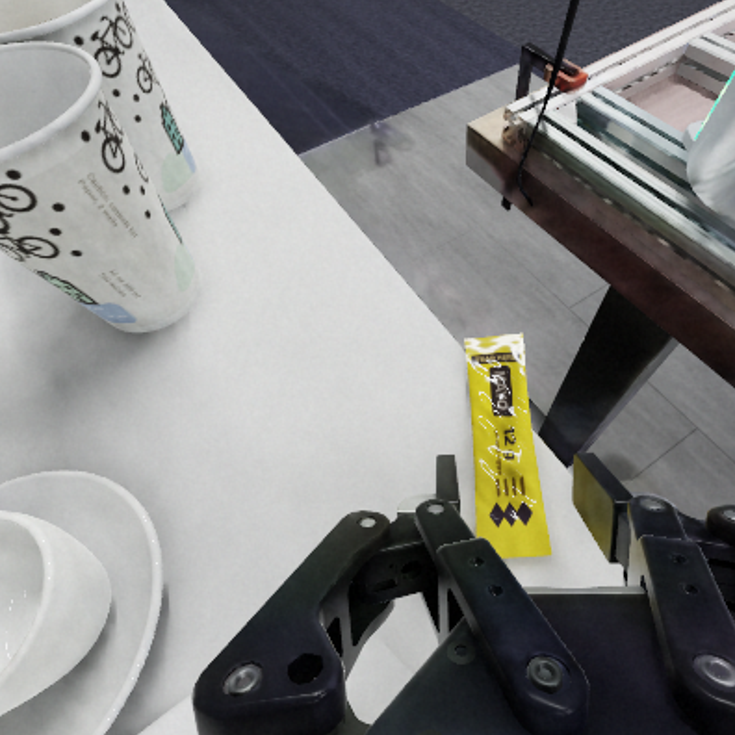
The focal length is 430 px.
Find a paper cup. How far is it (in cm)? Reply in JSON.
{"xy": [10, 177], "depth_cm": 15.5}
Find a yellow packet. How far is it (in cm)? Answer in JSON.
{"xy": [515, 468], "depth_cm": 19.3}
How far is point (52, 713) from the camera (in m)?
0.155
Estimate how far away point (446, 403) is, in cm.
21.9
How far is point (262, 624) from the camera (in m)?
0.081
